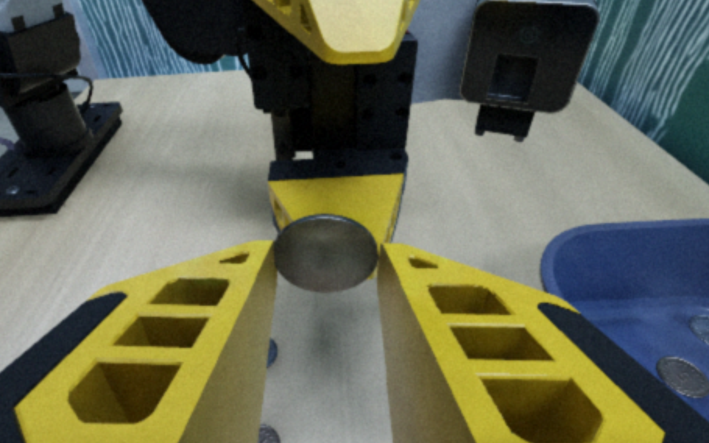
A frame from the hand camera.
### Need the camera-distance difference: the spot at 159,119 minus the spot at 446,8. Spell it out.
three hundred thirty-seven millimetres

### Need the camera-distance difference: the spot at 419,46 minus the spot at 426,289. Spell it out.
one hundred eleven millimetres

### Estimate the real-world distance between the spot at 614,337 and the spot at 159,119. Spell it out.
five hundred sixteen millimetres

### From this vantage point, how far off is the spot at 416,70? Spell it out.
one hundred ninety-two millimetres

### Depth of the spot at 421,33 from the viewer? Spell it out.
one hundred eighty-one millimetres

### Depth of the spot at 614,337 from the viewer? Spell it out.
two hundred eighty millimetres

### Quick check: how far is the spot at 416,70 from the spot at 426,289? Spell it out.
one hundred forty-five millimetres

